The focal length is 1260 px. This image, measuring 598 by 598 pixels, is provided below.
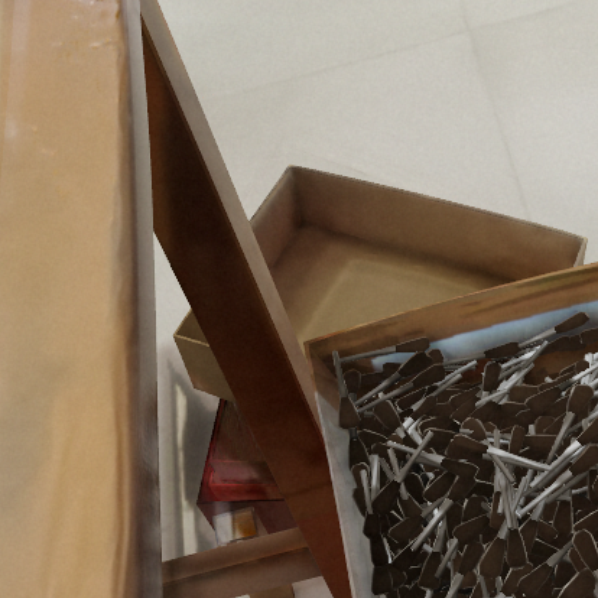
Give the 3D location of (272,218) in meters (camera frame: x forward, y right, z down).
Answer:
(1.286, -0.027, -0.082)

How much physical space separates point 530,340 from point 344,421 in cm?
9.8

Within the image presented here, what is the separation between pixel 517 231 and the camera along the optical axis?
120.9 cm

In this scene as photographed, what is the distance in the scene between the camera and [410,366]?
598 millimetres

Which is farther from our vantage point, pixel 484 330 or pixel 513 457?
pixel 484 330

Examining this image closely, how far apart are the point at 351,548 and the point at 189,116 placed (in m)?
0.266

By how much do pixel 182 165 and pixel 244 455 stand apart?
1.881ft

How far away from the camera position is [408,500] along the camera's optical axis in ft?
1.835

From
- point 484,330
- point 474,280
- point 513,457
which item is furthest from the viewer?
point 474,280

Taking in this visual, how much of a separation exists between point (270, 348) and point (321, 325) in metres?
0.416

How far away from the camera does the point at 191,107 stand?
2.306 ft

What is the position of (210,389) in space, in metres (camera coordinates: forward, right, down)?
(1.198, -0.084, 0.083)

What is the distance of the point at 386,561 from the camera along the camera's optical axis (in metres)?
0.543

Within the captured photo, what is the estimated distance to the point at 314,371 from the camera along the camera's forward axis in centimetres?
59.8

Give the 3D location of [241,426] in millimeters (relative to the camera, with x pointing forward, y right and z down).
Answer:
(1229, -55, 121)

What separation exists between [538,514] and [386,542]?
6.5cm

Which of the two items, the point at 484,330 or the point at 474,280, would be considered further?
the point at 474,280

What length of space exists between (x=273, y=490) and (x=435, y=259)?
0.963ft

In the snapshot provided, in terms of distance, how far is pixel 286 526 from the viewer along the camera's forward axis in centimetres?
118.6

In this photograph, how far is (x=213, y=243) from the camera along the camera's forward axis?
0.751m

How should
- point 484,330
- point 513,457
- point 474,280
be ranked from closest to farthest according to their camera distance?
point 513,457
point 484,330
point 474,280

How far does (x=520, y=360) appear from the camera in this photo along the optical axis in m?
0.602
